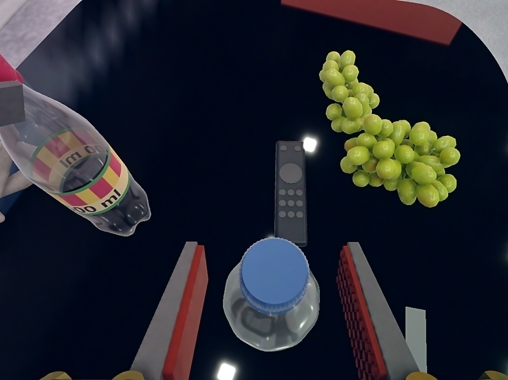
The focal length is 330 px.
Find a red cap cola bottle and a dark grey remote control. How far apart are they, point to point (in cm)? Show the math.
Red cap cola bottle: pixel (106, 185), depth ≈ 28.6 cm
Dark grey remote control: pixel (289, 219), depth ≈ 38.3 cm
Gap across the image ≈ 16.7 cm
Depth gap = 38.3 - 28.6 = 9.7 cm
Distance = √(gap across the image² + depth gap²) = √(16.7² + 9.7²) = 19.3 cm
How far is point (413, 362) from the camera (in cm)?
9.8
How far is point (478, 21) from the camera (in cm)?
108.9
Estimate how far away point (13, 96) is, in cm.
18.0
